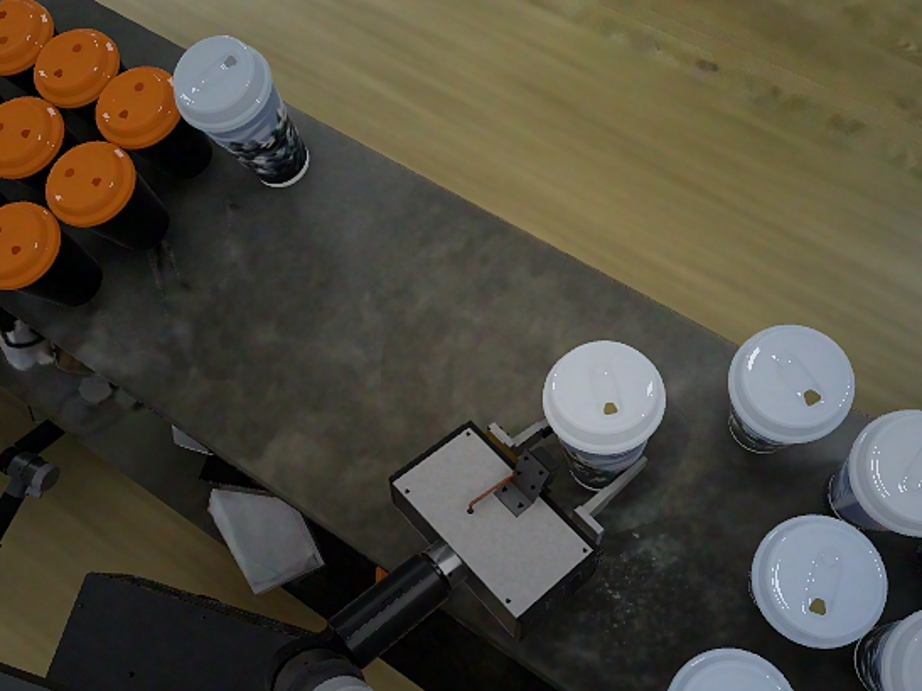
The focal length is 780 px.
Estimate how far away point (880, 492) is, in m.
0.545
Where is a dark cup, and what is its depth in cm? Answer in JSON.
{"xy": [73, 270], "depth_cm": 77.8}
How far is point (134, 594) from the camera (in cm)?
143.0
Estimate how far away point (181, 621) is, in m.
1.408
